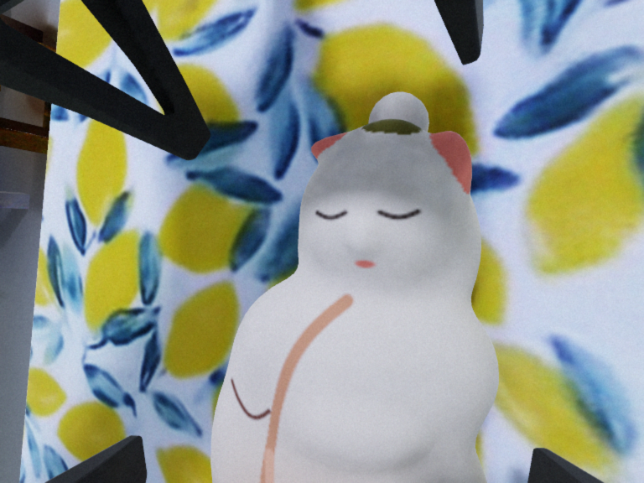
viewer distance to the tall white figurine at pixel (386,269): 10.5 centimetres
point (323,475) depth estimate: 10.3 centimetres
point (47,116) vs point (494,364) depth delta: 109.7 centimetres
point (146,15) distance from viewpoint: 12.5 centimetres
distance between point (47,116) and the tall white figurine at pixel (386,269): 146.3 centimetres
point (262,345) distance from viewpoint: 11.4 centimetres
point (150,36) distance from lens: 12.5 centimetres
